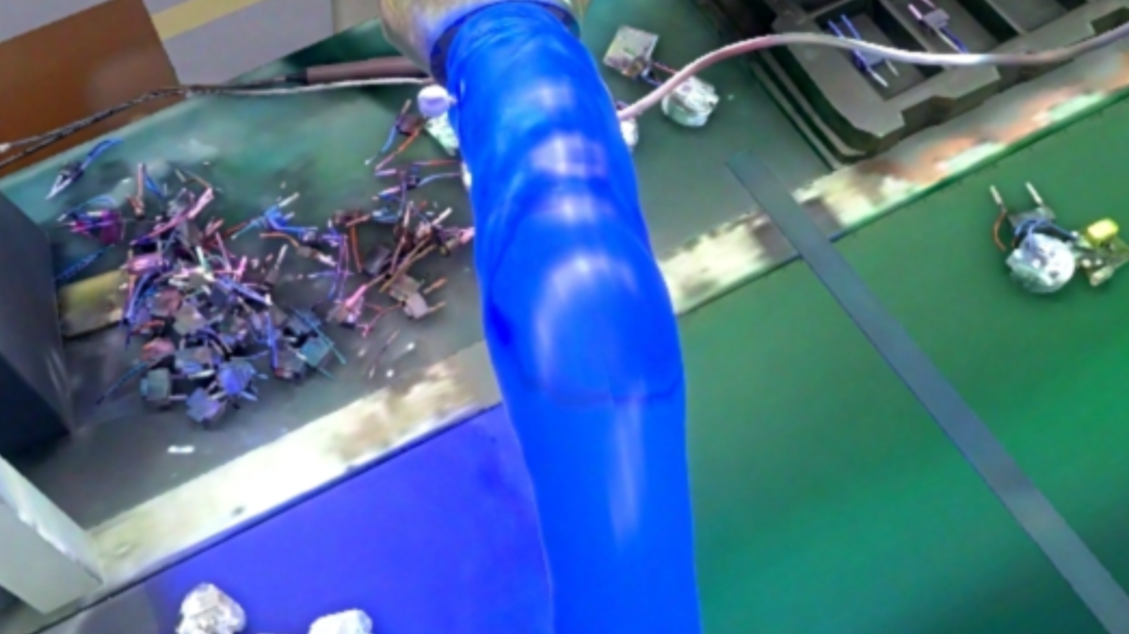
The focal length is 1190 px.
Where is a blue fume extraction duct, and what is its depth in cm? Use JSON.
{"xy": [530, 1], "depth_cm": 75.5}
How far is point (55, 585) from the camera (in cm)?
75.8
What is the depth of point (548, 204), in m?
0.640
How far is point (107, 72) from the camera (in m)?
1.441
